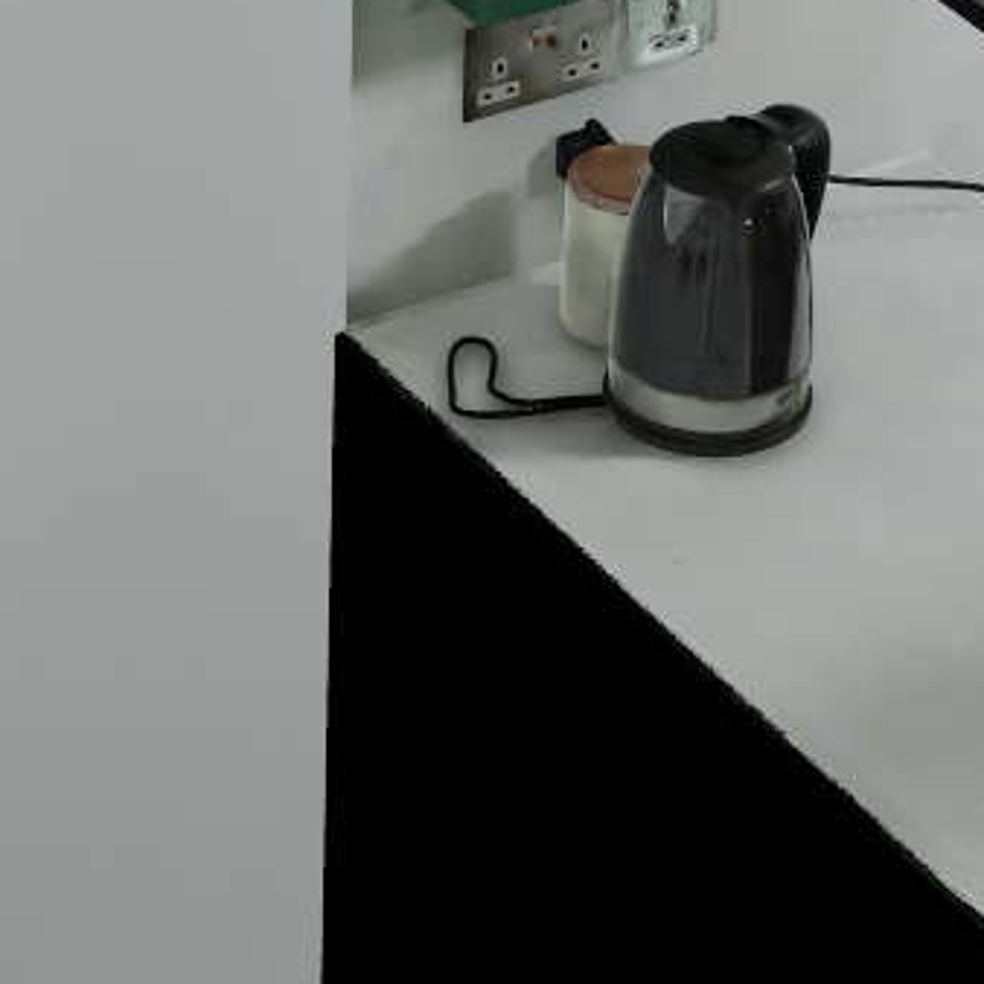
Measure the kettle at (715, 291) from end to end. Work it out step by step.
Actual span ~ 24.5 cm
Edges: (703, 430), (731, 116)
Apparent span = sqrt((731 - 703)**2 + (430 - 116)**2) = 315 px
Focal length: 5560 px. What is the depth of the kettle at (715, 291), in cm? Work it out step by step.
Depth = focal length * actual span / apparent span = 5560 * 24.5 / 315 = 432.4 cm
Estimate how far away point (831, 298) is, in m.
4.544
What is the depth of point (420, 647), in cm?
448.2
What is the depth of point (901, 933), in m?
3.959
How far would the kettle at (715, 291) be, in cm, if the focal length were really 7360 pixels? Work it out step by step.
Depth = focal length * actual span / apparent span = 7360 * 24.5 / 315 = 572.4 cm
